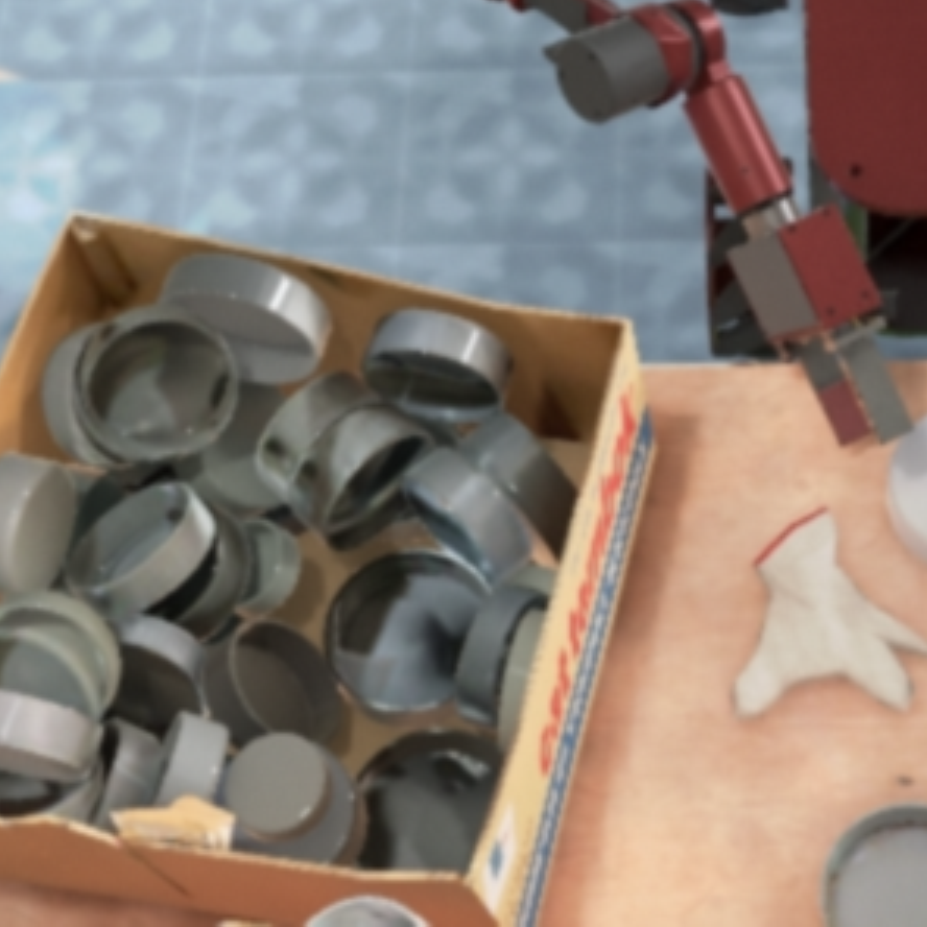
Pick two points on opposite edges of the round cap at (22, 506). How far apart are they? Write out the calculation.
Actual span ≈ 9.0 cm
Endpoints: (4, 597), (32, 457)
Span in the image = √((32 − 4)² + (597 − 457)²) = 143 px
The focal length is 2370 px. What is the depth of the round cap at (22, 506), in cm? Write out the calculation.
Depth = focal length × actual span ÷ span in the image = 2370 × 9.0 ÷ 143 = 149.2 cm
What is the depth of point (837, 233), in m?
1.534
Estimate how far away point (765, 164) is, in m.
1.587
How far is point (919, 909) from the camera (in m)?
1.505
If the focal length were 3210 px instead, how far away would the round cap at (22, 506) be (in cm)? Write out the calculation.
Depth = focal length × actual span ÷ span in the image = 3210 × 9.0 ÷ 143 = 202.0 cm
